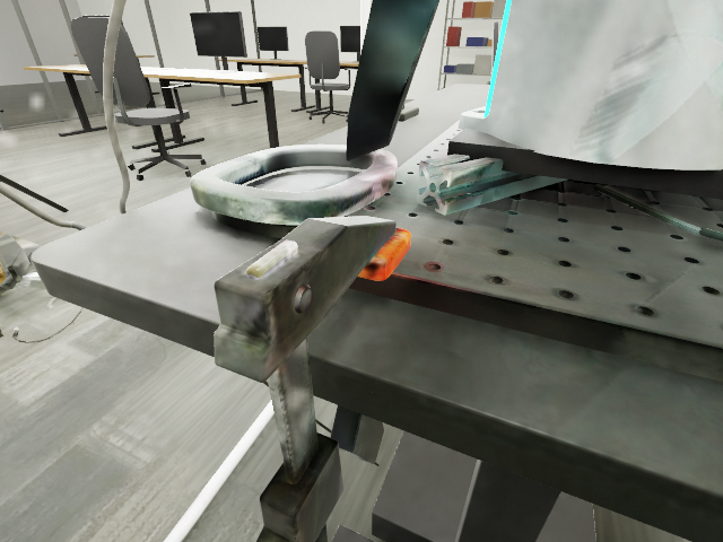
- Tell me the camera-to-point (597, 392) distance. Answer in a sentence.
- The distance between the lens and point (597, 392) is 11.6 cm.
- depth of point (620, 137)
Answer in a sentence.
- The distance from the camera to point (620, 137) is 17.5 cm.
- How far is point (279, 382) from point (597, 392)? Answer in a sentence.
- Point (279, 382) and point (597, 392) sit about 9.9 cm from each other.
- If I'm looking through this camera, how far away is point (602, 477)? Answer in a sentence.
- Relative to the camera, point (602, 477) sits at a depth of 10.2 cm.
